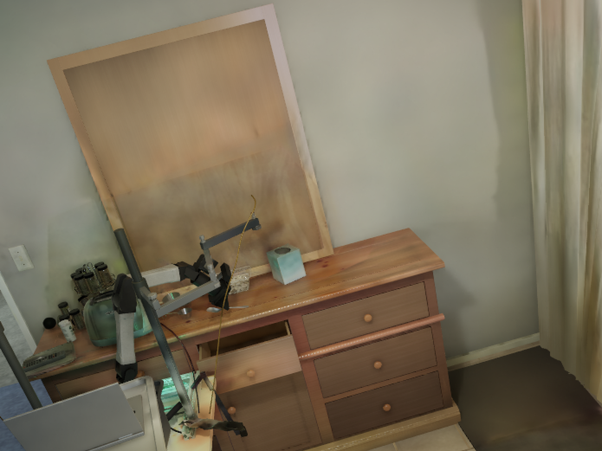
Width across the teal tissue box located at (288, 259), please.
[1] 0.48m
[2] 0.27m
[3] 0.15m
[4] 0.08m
3
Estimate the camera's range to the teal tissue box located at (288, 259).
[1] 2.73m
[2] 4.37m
1
